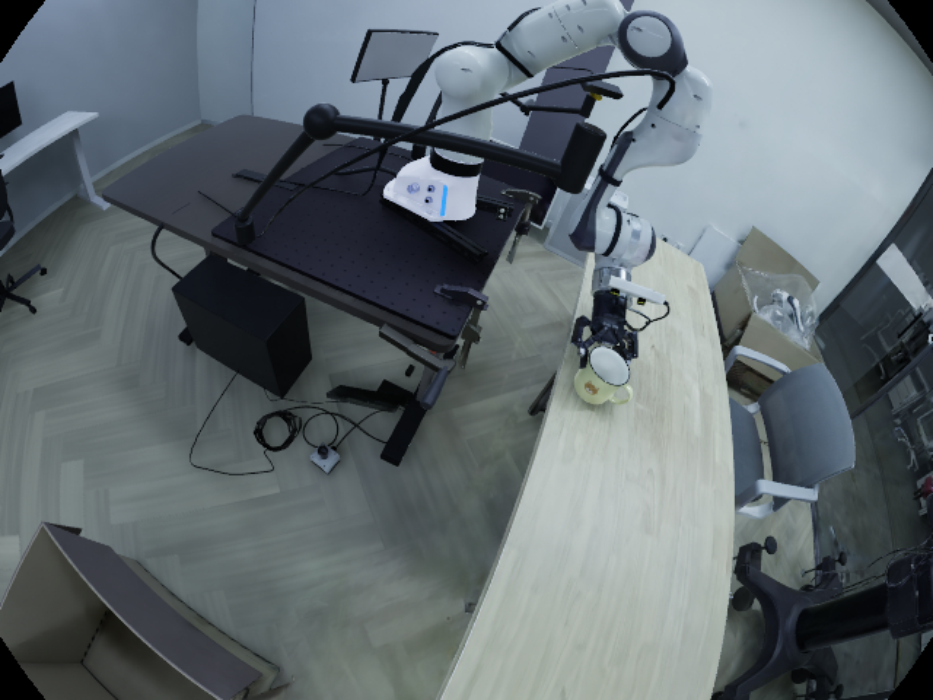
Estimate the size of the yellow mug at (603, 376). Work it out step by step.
Real size ≈ 11.4 cm
Endpoints: (603, 345), (603, 402)
Size in pixels = 402 − 345 = 57 px
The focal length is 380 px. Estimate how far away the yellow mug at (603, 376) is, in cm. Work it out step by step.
Depth = focal length × real size / size in pixels = 380 × 11.4 / 57 = 76.0 cm
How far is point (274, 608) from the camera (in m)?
0.86
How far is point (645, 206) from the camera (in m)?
2.17
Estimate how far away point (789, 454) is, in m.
0.95
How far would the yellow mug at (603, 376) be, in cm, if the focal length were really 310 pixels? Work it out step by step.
Depth = focal length × real size / size in pixels = 310 × 11.4 / 57 = 62.0 cm
